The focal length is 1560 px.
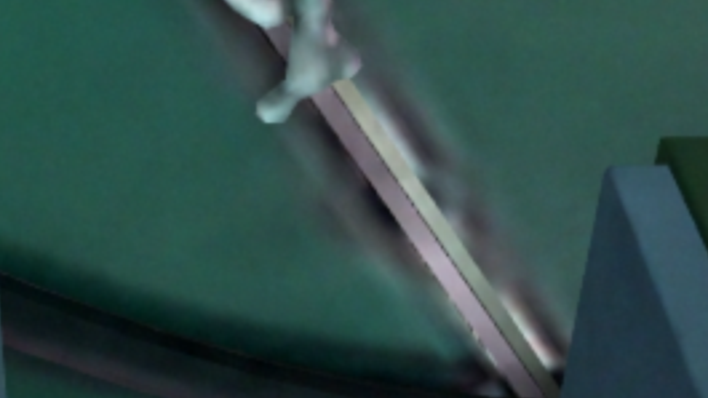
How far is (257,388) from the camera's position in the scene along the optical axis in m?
0.14

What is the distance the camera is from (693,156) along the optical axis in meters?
0.08

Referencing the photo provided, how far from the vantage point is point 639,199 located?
79 mm

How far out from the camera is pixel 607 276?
0.266 ft

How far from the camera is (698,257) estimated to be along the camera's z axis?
0.07m

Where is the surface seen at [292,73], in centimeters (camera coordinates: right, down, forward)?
(-0.5, -1.0, 12.8)

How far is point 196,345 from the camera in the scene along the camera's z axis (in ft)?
0.47

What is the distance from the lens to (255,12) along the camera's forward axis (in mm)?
124

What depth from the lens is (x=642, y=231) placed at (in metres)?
0.08

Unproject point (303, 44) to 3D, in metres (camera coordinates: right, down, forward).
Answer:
(-0.004, -0.013, 0.126)

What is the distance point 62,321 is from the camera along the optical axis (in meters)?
0.14
